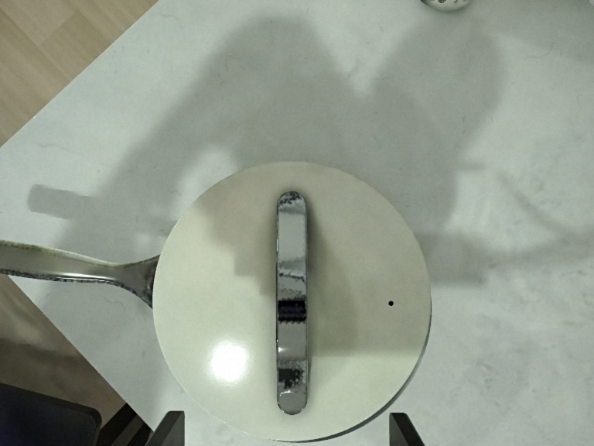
fingertip closer (the white pot at pixel (47,262) or pixel (265,382)) = pixel (265,382)
lateral and vertical end effector move to the pot lid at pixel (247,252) (m) = left by 0.03, up by 0.07
pixel (379,231) vertical alignment error from the tool axis, hand camera (m) = up by 0.09
left-right and up-down from the gripper axis to pixel (1,258) (m) = left by 0.21, up by 0.07
sideways alignment to pixel (379,231) (m) = right by 0.07
the pot lid forward offset from fingertips along the approach axis (m) = 0.12
gripper approach distance pixel (379,231) (m) = 0.12
